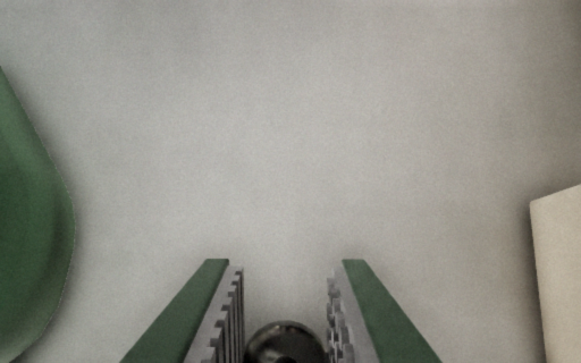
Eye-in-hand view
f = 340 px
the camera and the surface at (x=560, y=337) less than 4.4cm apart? Nope
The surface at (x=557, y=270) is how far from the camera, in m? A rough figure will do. About 0.09m.
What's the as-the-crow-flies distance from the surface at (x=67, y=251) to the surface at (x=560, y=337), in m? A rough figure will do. Best guess: 0.14m.
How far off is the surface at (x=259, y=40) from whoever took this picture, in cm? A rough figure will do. Estimated at 12cm.
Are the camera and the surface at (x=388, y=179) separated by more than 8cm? Yep
